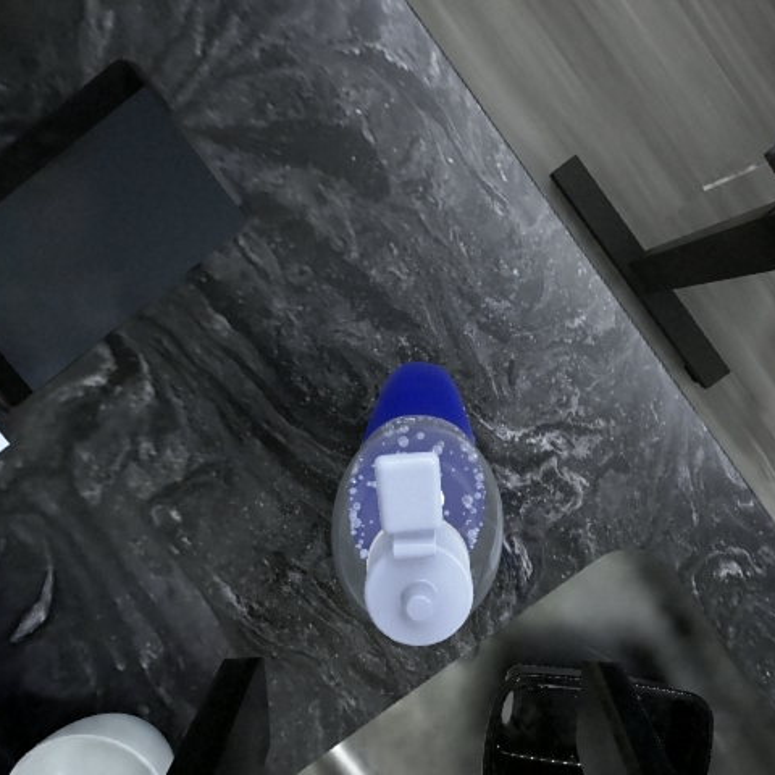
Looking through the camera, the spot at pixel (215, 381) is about 402 millimetres away.
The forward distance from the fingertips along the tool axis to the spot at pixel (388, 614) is 31 millimetres.
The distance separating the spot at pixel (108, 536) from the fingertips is 388 millimetres.
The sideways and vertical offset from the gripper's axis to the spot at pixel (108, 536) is 239 millimetres left and 118 millimetres down.
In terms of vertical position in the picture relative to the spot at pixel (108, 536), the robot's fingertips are further down.
